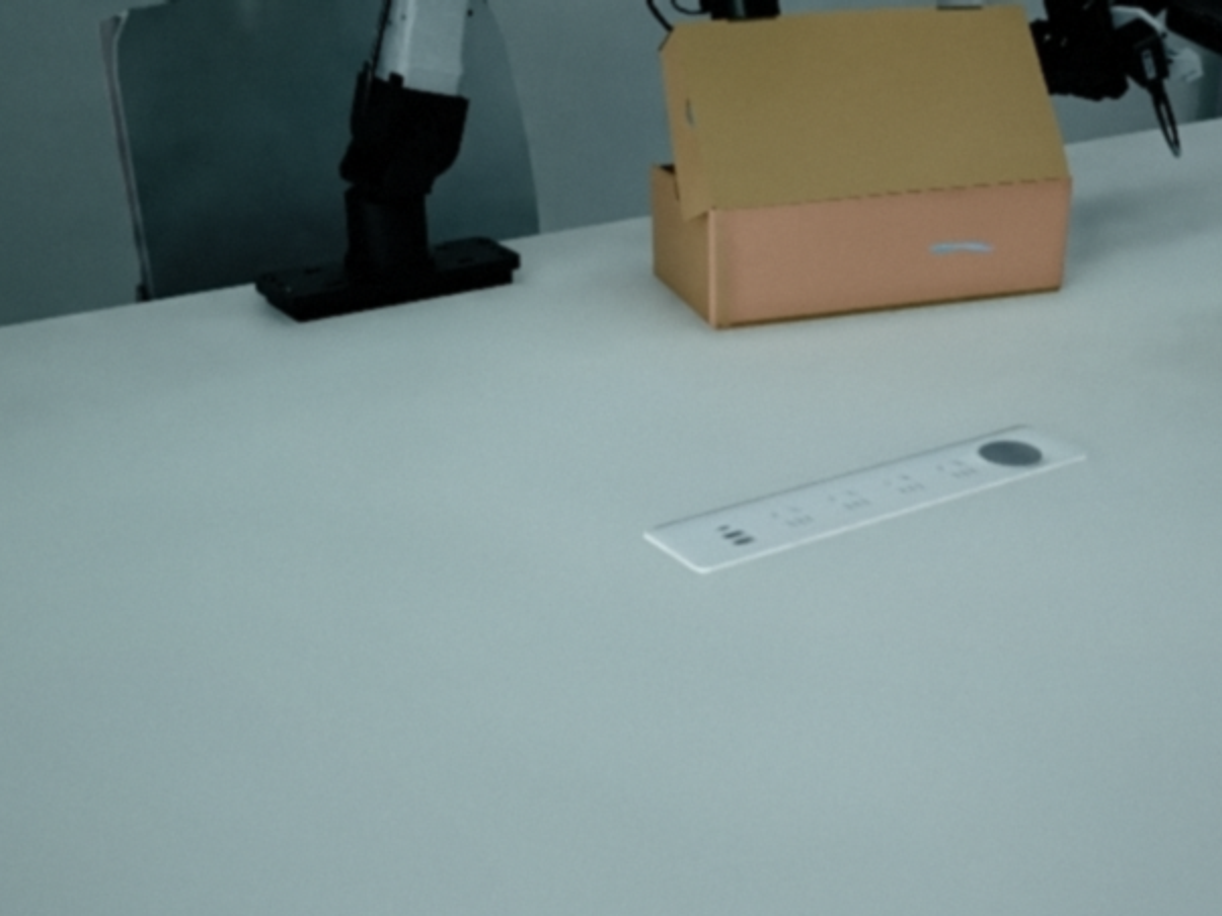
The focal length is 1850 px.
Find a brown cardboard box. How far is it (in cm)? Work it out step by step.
Location: (953, 146)
Endpoints: (650, 180), (1063, 149)
Size in the image = sqrt((1063 - 650)^2 + (180 - 149)^2) = 414 px
True size: about 32.2 cm
Depth = focal length * true size / size in the image = 1850 * 32.2 / 414 = 143.9 cm
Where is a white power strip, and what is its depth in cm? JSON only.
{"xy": [791, 521], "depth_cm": 105.9}
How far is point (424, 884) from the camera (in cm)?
74.2
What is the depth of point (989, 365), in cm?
131.1
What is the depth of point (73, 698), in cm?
87.3
